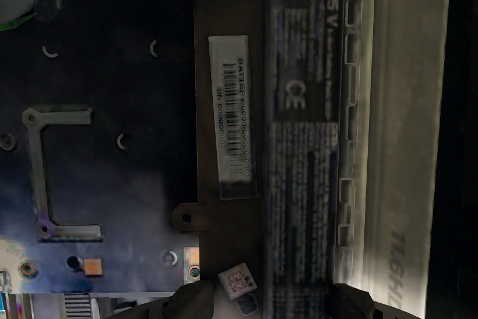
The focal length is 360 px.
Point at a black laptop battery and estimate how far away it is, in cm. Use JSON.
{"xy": [248, 247], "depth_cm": 10.9}
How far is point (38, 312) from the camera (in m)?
0.147
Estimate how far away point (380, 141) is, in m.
0.131
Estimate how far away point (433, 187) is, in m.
0.114
